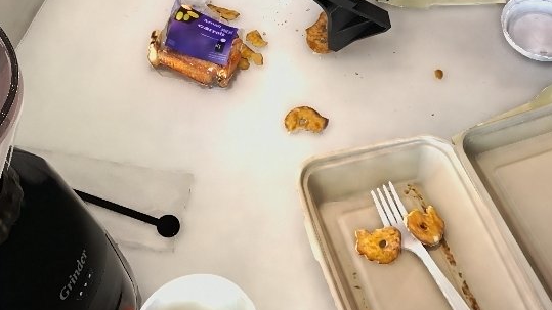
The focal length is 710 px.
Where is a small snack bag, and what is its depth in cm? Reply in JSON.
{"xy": [208, 52], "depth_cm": 71.6}
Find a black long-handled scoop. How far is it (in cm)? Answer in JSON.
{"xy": [170, 221], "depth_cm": 64.6}
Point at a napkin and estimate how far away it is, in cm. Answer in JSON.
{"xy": [124, 180], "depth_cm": 67.2}
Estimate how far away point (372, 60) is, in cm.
76.2
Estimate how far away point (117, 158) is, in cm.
68.8
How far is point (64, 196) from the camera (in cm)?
44.0
